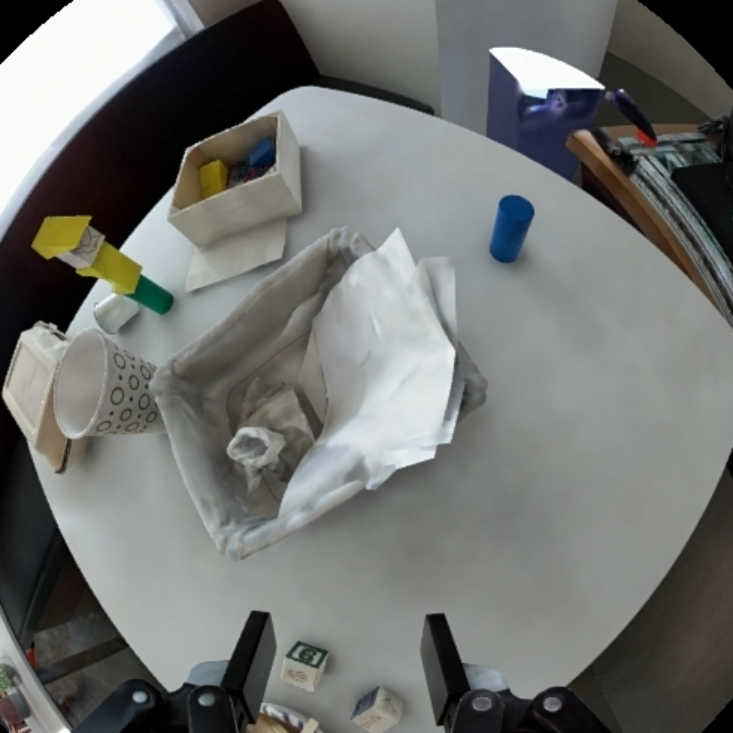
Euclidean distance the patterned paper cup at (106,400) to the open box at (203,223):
21 cm.
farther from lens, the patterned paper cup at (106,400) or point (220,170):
Point (220,170).
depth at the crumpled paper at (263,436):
20 cm.
